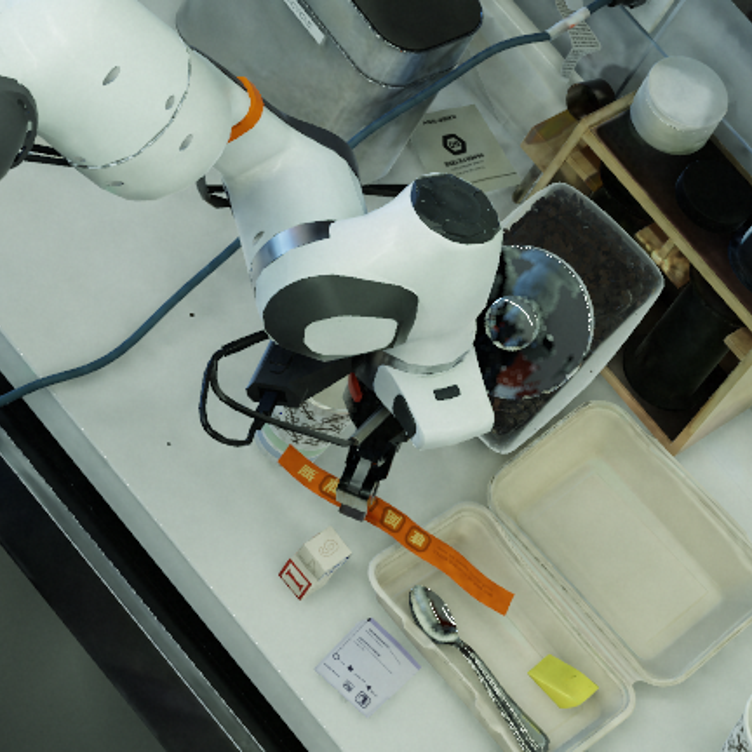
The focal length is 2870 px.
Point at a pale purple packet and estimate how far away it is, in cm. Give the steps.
Pixel: (369, 660)
Edge pixels: (340, 640), (395, 692)
Size in the image = √((395 - 340)² + (692 - 640)²) = 76 px
Actual size ≈ 6.2 cm
Depth = focal length × actual size / size in the image = 2870 × 6.2 / 76 = 234.1 cm
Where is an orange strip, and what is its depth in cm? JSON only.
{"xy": [422, 547], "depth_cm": 231.6}
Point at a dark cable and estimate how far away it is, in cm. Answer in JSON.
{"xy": [33, 387], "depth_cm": 236.6}
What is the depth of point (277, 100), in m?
2.577
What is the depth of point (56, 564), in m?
2.396
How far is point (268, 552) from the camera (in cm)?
237.1
